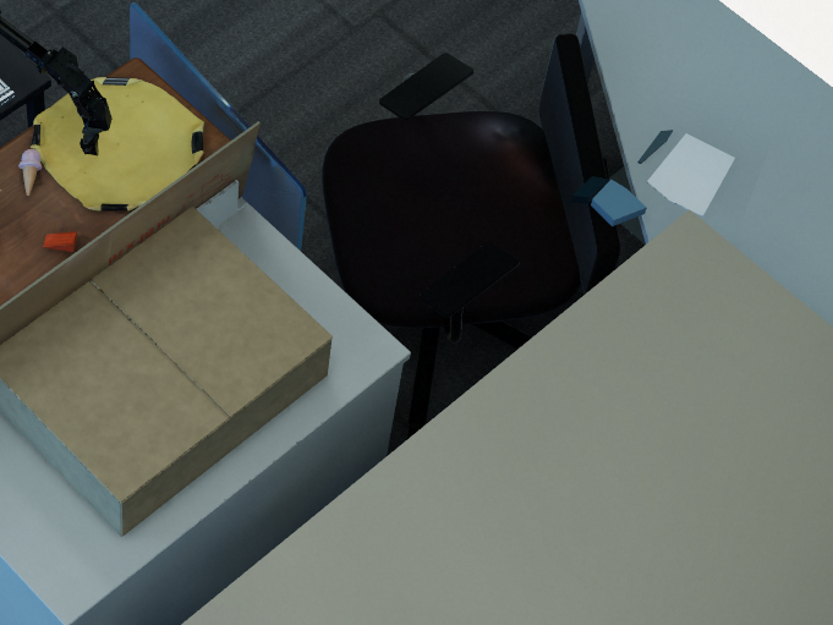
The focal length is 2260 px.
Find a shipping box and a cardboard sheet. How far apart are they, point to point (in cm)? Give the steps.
Shipping box: pixel (229, 351), depth ≈ 400.8 cm
Cardboard sheet: pixel (237, 166), depth ≈ 421.6 cm
Offset in the image plane ≈ 33.4 cm
Depth offset = 421.6 - 400.8 = 20.8 cm
Total distance = sqrt(offset in the image plane^2 + depth offset^2) = sqrt(33.4^2 + 20.8^2) = 39.3 cm
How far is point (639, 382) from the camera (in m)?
3.97
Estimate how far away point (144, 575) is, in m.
3.97
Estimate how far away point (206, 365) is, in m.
3.99
